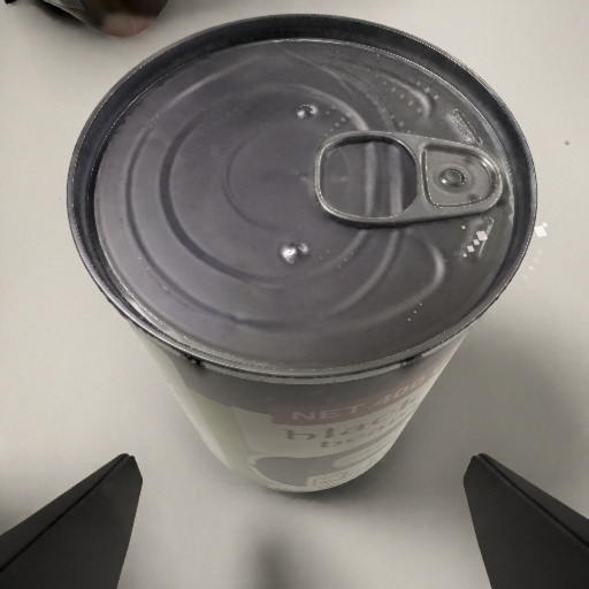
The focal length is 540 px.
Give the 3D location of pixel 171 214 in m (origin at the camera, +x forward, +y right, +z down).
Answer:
(0.087, -0.020, -0.013)

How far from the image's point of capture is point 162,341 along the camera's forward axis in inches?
2.83

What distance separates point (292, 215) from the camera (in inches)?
3.43

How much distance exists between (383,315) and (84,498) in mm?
60

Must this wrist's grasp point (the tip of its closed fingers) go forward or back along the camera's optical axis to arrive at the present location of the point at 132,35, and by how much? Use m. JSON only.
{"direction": "forward", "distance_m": 0.148}

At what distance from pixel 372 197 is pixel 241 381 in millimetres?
37

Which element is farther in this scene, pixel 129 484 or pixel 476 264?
pixel 129 484

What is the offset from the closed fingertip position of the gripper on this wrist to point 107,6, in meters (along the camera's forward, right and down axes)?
(0.139, -0.092, -0.177)

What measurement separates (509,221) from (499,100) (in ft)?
0.076

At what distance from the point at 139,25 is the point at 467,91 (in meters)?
0.223

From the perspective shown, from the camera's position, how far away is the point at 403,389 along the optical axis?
3.50 inches

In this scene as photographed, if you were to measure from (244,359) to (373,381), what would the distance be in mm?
19

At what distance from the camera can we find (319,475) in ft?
0.449

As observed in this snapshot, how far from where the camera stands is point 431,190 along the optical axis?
8.8 centimetres

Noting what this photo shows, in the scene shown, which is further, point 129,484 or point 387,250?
point 129,484

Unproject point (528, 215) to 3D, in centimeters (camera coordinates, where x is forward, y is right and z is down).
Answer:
(8.2, 3.6, -1.2)

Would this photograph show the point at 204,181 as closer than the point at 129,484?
Yes

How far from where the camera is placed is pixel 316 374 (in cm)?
6.9

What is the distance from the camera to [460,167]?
9.1 cm

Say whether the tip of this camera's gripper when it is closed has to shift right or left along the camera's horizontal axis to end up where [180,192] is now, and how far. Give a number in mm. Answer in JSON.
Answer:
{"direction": "left", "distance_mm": 21}

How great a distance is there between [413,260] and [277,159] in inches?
1.17

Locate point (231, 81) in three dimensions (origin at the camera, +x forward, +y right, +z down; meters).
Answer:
(0.102, -0.012, -0.041)

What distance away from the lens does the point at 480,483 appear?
0.112m

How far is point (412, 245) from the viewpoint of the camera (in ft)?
0.275

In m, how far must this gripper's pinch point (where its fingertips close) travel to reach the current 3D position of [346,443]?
0.015
